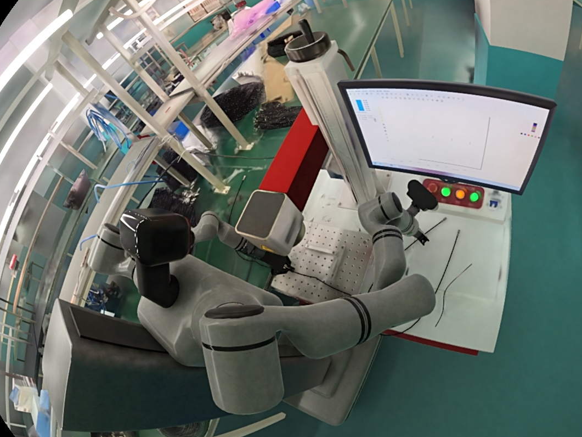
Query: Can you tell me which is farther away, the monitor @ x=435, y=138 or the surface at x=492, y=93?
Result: The monitor @ x=435, y=138
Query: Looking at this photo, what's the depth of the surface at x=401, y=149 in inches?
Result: 21.9 in
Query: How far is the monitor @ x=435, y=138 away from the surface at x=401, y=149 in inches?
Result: 4.0 in
